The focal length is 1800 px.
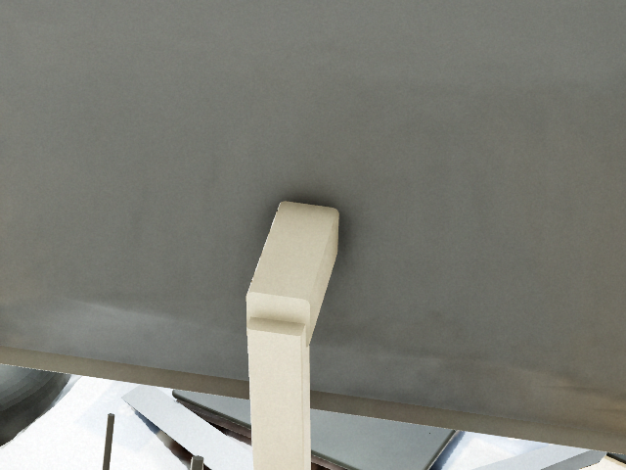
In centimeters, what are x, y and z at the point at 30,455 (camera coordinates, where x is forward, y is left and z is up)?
(105.9, 16.6, -12.9)

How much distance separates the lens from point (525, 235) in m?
0.870

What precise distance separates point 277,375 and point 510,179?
14.4cm

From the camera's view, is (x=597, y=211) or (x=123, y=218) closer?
(x=597, y=211)

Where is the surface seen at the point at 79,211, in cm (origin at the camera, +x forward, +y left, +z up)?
(91.7, 11.9, 1.2)

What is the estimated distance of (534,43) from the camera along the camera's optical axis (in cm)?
81.8

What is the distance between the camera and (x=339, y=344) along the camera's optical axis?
3.078 feet

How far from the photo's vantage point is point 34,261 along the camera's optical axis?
3.097 ft

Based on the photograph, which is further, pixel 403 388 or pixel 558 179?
pixel 403 388

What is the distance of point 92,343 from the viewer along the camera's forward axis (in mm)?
993

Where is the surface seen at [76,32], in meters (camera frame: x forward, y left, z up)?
(0.855, 0.112, 0.096)

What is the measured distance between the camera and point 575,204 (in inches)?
33.63

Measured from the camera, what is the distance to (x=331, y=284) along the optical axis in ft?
2.991

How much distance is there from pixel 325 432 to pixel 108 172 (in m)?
0.246

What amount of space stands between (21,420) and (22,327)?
0.422ft

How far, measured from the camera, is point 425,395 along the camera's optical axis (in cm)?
96.9

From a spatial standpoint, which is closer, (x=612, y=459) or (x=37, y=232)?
(x=37, y=232)

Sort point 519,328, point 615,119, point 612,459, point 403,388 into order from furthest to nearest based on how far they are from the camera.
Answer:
point 612,459
point 403,388
point 519,328
point 615,119

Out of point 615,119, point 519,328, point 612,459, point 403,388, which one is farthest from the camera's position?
point 612,459

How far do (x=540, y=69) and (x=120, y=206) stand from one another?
22.8 cm

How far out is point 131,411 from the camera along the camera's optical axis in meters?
1.091

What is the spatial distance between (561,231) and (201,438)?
0.967ft

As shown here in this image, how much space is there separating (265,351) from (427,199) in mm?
109
